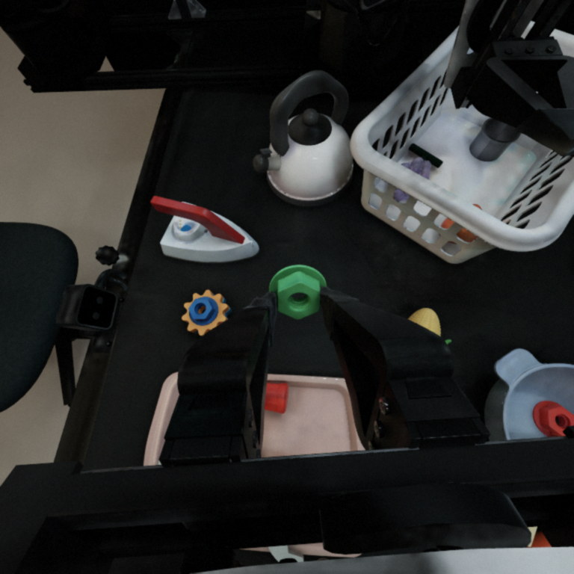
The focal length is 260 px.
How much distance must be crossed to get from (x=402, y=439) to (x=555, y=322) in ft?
1.16

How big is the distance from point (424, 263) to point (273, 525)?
32.2 centimetres

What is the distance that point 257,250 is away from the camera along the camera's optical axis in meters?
0.34

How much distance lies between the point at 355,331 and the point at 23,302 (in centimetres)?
85.6

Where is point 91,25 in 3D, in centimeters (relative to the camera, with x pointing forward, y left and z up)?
(48.4, 36.7, 49.2)

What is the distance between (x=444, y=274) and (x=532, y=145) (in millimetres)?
233

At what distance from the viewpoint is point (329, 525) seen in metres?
0.04

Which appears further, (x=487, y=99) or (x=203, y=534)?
(x=487, y=99)

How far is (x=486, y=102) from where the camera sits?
0.16m

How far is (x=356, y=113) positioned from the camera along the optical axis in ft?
1.35

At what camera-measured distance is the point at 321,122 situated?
307 millimetres

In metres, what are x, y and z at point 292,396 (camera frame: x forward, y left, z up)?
(0.280, -0.006, -0.119)

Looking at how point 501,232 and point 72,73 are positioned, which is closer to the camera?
point 501,232

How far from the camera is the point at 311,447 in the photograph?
26.3 centimetres

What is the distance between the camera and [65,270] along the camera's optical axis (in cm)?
66.7

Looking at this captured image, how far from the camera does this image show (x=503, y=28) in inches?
6.06

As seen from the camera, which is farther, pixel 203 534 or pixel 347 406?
pixel 347 406

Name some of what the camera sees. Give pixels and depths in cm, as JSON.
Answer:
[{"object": "white basket", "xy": [442, 196], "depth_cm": 22.3}, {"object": "white toy kettle", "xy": [315, 177], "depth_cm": 32.2}, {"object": "green toy", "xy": [301, 280], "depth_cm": 13.8}]
